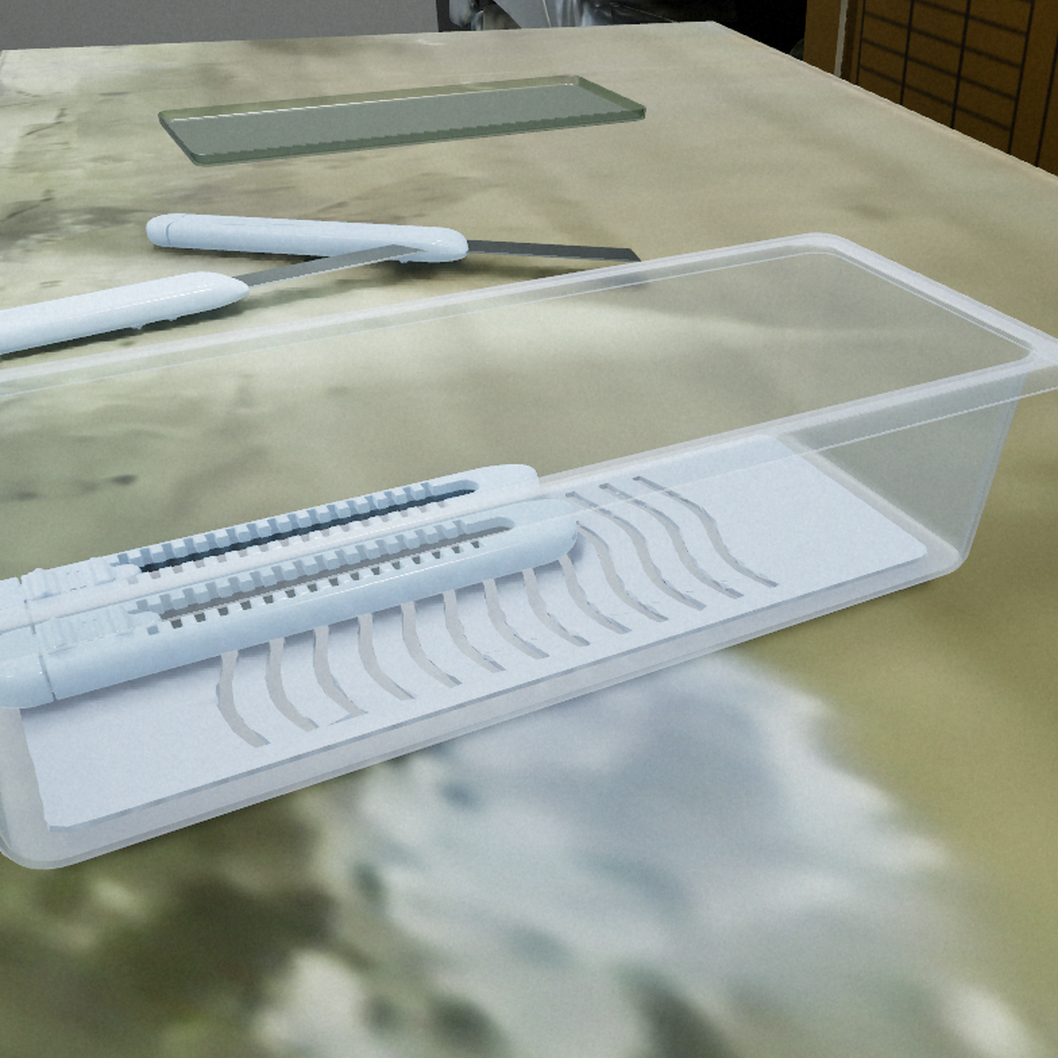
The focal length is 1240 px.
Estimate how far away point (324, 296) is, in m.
0.528
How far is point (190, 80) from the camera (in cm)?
86.9
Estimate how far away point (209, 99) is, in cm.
82.3
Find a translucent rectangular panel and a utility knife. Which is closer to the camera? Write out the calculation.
Translucent rectangular panel: at (396, 118), depth ≈ 78.3 cm
Utility knife: at (132, 297), depth ≈ 48.4 cm
Comparison: 48.4 < 78.3
Closer to the camera: utility knife
